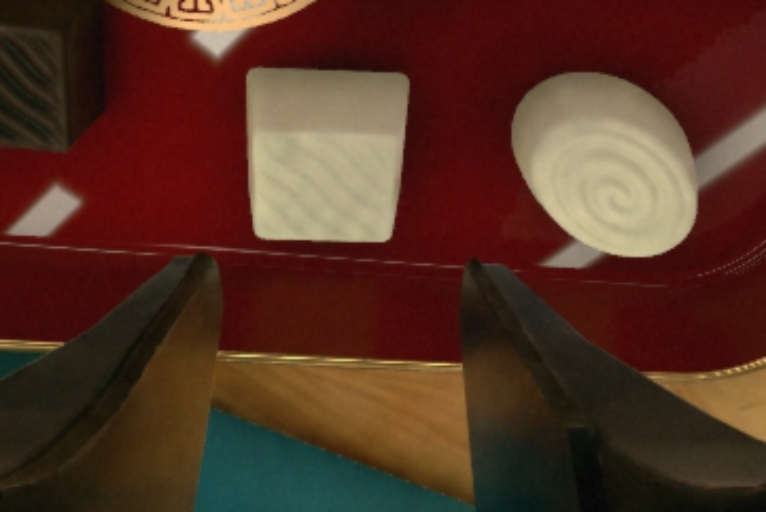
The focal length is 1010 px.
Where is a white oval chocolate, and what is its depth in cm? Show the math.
Location: (595, 156)
Edge pixels: (533, 87), (684, 237)
Apparent size = √((684 − 533)² + (237 − 87)²) = 213 px
True size ≈ 3.8 cm
Depth = focal length × true size ÷ apparent size = 1010 × 3.8 ÷ 213 = 18.0 cm
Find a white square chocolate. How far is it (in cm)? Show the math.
Location: (340, 145)
Edge pixels: (323, 239), (328, 70)
Apparent size = √((328 − 323)² + (239 − 70)²) = 169 px
True size ≈ 2.8 cm
Depth = focal length × true size ÷ apparent size = 1010 × 2.8 ÷ 169 = 16.7 cm
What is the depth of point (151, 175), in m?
0.180
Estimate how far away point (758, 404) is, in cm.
22.9
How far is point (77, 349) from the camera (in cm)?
10.4
